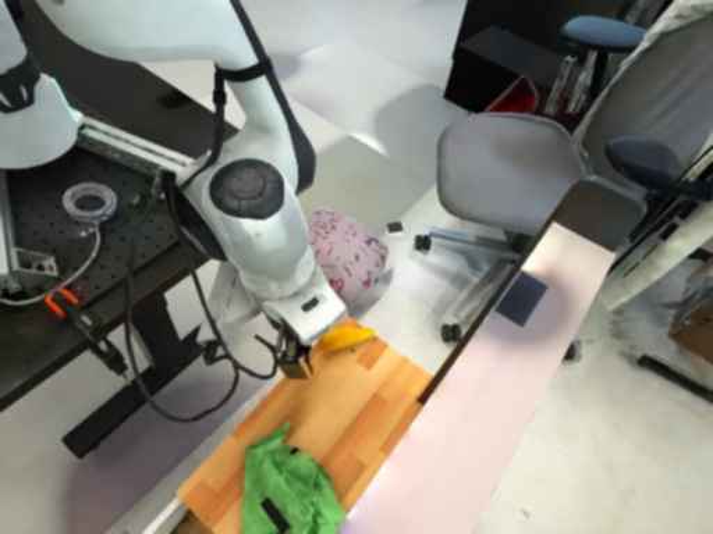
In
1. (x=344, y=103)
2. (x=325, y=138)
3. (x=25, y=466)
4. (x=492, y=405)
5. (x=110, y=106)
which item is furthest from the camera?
(x=344, y=103)

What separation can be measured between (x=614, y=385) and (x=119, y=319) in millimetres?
1479

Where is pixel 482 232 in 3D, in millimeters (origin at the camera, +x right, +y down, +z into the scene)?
(513, -139, 1839)

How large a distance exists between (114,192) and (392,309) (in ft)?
3.305

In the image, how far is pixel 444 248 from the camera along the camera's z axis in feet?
5.792

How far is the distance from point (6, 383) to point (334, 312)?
1.365ft

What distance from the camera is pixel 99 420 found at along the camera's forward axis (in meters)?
1.128

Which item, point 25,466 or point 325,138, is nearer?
point 25,466

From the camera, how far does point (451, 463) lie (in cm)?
25.6

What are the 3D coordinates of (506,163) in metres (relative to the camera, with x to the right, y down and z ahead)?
(0.437, -0.303, 1.317)

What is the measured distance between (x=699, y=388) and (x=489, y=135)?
107.4 centimetres

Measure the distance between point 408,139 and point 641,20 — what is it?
0.987m

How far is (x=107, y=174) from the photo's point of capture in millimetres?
770

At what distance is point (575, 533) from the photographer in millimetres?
1192

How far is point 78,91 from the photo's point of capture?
914 mm

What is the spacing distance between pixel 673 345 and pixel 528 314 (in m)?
1.633

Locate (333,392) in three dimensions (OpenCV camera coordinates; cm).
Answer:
(-3.9, 21.3, 76.3)

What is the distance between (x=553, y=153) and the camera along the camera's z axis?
137.2cm

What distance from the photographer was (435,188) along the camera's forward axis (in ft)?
6.483

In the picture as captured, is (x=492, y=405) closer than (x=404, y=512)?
No

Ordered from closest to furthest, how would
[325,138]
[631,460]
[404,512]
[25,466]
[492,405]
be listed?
[404,512]
[492,405]
[25,466]
[631,460]
[325,138]

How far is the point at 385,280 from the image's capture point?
1.638 metres

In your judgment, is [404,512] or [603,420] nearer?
[404,512]
